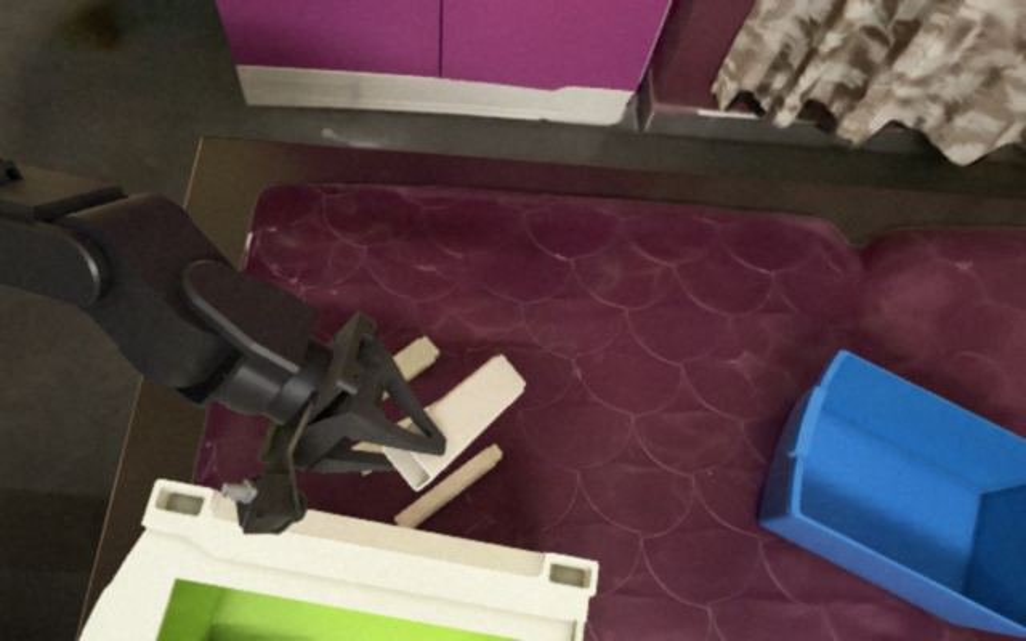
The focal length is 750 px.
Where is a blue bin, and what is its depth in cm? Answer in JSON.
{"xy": [954, 476], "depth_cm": 106.9}
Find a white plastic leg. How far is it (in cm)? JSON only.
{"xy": [491, 457], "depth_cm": 98.7}
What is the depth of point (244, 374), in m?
0.430
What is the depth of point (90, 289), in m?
0.409
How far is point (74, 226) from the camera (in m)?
0.412
